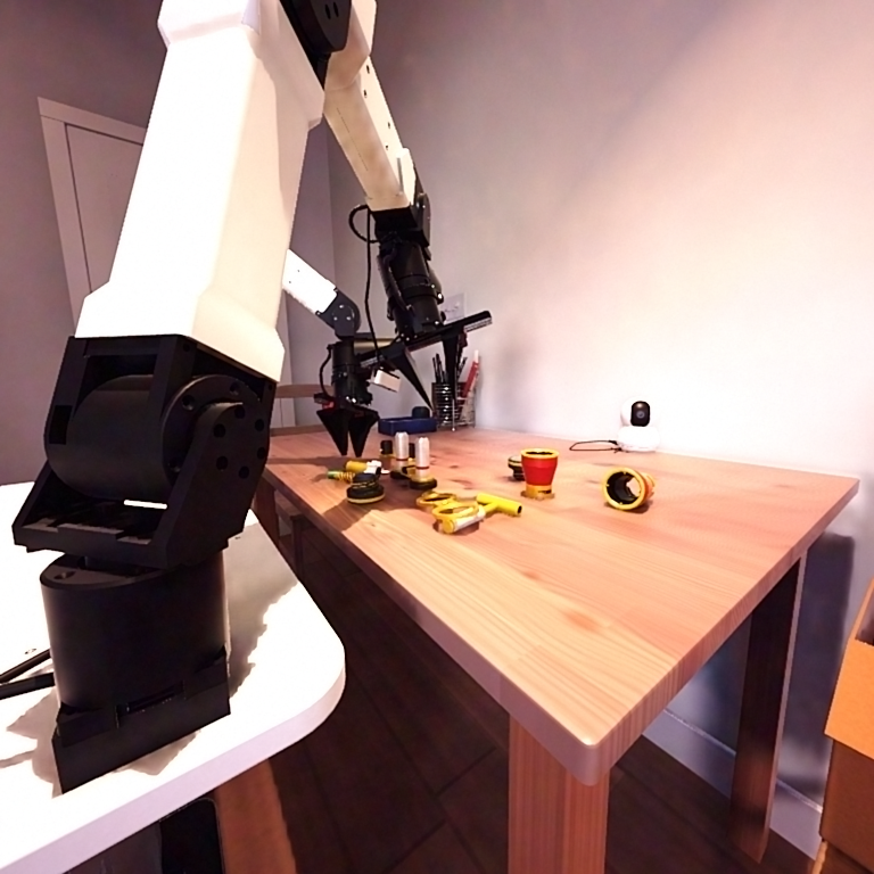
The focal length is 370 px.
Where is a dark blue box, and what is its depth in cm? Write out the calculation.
Location: (388, 426)
Edges: (377, 428), (436, 423)
Size in the image = √((436 - 377)² + (428 - 423)²) = 59 px
Actual size ≈ 19.1 cm
Depth = focal length × actual size / size in the image = 370 × 19.1 / 59 = 119.8 cm
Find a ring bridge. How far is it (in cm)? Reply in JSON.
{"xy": [443, 505], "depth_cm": 44.1}
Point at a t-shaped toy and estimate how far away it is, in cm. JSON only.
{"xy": [508, 508], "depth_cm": 44.9}
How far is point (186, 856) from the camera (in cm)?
60.9
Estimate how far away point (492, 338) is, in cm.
124.8
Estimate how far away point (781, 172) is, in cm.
64.5
